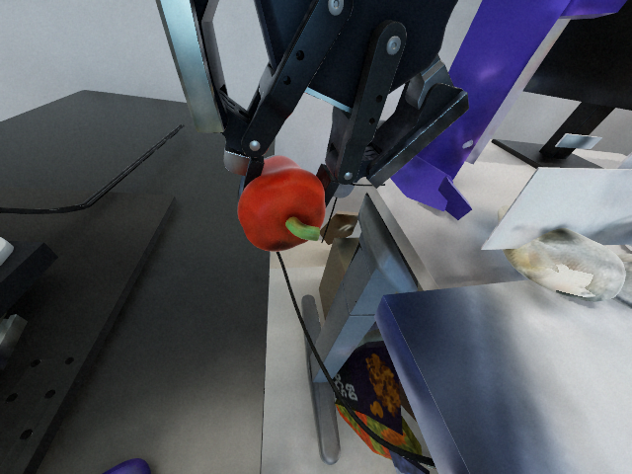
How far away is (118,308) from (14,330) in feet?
0.238

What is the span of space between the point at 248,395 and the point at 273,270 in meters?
0.987

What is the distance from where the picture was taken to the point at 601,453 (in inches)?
3.97

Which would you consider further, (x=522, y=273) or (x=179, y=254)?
(x=179, y=254)

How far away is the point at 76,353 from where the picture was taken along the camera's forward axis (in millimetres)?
210

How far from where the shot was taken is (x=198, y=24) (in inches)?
2.88

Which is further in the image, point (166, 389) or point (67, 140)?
point (67, 140)

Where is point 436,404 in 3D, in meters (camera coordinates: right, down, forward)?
(0.058, 0.080, 0.107)

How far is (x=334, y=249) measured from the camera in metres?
0.889

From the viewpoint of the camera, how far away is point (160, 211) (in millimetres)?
359

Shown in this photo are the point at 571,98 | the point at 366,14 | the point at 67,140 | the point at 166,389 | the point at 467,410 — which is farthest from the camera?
the point at 67,140

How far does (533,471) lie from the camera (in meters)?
0.093

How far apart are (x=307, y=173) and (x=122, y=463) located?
24.1 centimetres

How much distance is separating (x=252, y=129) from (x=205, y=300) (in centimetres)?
24.5

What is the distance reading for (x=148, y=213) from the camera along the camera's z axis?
352 millimetres

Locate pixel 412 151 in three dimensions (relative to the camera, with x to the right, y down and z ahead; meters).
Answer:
(0.052, -0.046, 0.122)

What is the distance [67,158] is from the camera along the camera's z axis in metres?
0.444
